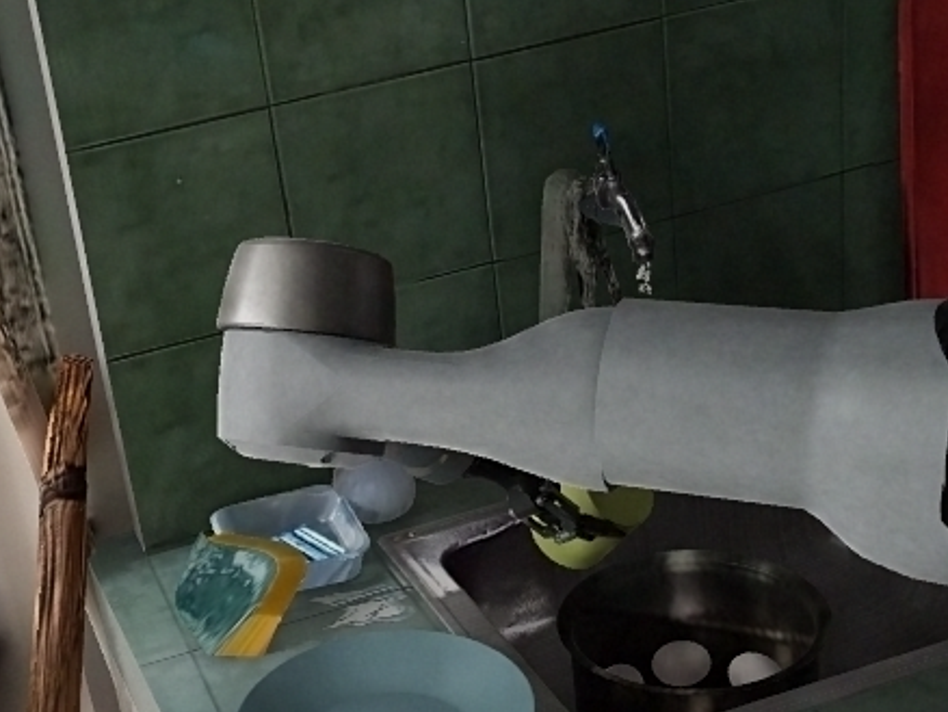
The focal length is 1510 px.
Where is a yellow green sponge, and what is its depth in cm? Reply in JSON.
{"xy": [226, 600], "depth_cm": 135.3}
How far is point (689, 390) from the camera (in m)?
0.66
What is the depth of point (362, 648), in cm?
126.6
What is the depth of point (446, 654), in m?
1.24
